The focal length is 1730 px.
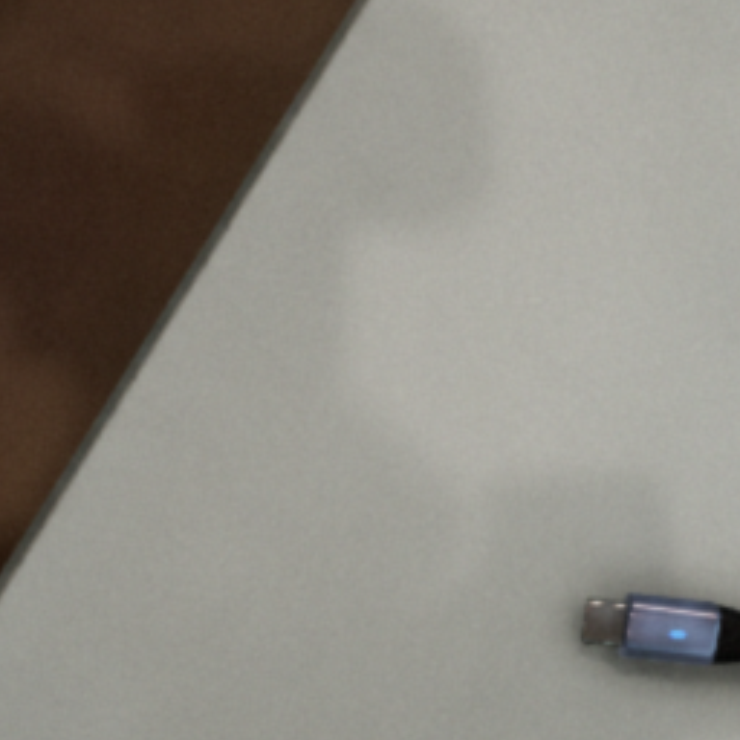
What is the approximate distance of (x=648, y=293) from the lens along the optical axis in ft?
1.001

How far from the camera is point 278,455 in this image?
10.97 inches

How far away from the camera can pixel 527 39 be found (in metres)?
0.306

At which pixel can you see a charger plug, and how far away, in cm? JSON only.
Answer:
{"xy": [680, 640], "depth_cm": 28.5}

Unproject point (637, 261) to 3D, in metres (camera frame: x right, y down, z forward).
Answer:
(0.047, -0.019, 0.305)

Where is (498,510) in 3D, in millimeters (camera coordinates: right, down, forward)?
(22, 24, 289)

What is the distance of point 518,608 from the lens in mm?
287

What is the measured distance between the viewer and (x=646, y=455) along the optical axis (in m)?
0.299

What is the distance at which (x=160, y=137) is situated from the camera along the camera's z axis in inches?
41.87

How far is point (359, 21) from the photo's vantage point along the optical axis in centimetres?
29.7

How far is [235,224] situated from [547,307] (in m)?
0.056

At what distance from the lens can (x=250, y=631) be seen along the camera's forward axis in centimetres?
27.2

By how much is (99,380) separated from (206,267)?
0.756 meters
